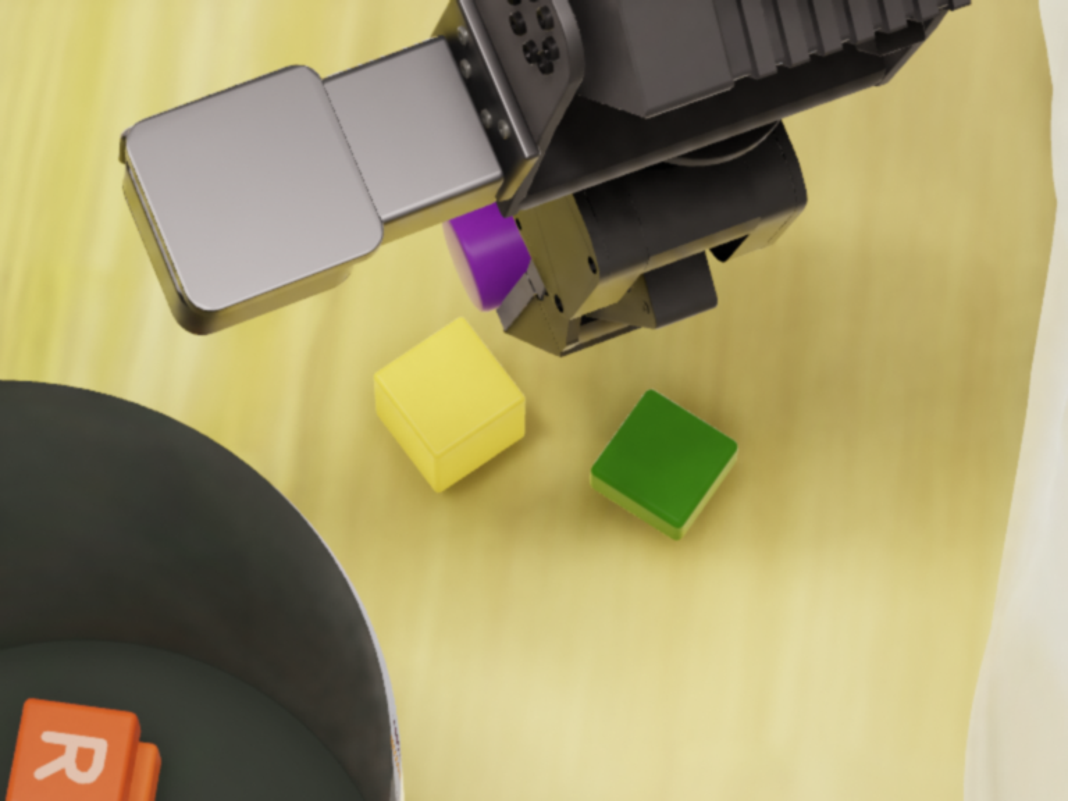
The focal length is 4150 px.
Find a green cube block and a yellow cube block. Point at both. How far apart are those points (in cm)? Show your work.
Green cube block: pixel (679, 454), depth ≈ 116.1 cm
Yellow cube block: pixel (434, 426), depth ≈ 114.7 cm
Gap across the image ≈ 6.9 cm
Depth gap = 116.1 − 114.7 = 1.4 cm
Total distance = √(gap across the image² + depth gap²) = √(6.9² + 1.4²) = 7.0 cm
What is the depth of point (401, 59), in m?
0.892
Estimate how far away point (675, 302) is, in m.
0.972
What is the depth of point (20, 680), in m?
1.148
